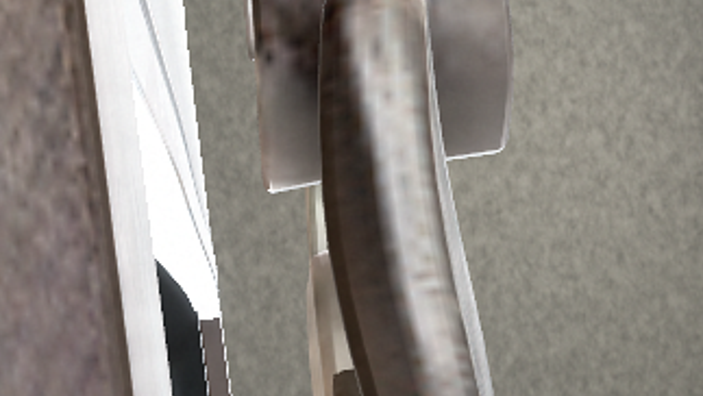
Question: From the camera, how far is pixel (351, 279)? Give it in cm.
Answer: 15.9cm

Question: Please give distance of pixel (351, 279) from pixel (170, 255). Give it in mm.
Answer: 1293mm

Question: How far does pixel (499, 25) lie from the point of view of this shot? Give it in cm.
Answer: 18.4cm

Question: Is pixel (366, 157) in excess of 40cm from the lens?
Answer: no

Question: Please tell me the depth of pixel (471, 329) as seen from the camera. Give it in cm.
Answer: 16.7cm

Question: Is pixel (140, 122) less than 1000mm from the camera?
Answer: yes

